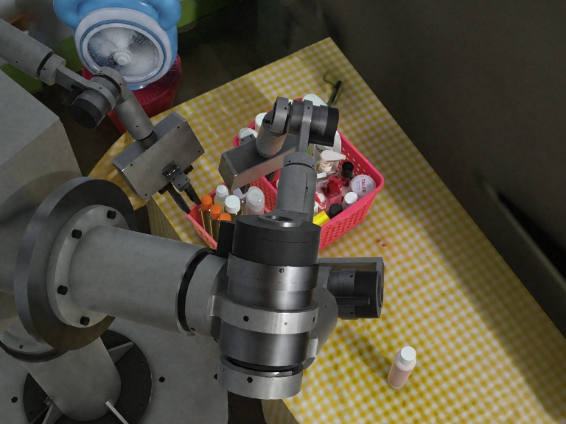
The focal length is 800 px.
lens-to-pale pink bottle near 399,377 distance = 4.6 ft
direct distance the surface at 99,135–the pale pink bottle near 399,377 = 4.0 ft
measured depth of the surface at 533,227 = 6.0 ft
